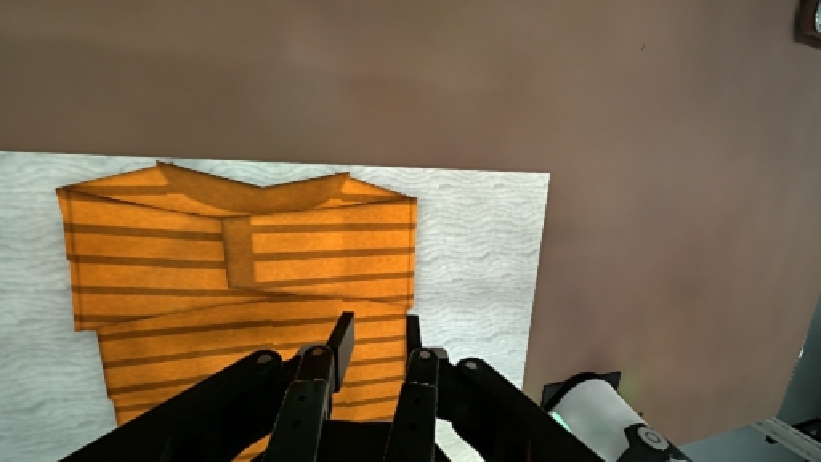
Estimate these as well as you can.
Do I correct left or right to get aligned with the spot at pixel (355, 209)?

left

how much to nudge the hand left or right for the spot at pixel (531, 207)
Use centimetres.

16.1 right

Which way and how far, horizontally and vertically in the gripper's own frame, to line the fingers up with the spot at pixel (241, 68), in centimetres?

16.1 left; 20.8 up

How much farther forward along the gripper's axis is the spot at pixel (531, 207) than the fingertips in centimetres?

16.8

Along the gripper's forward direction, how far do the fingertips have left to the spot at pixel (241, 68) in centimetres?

16.8

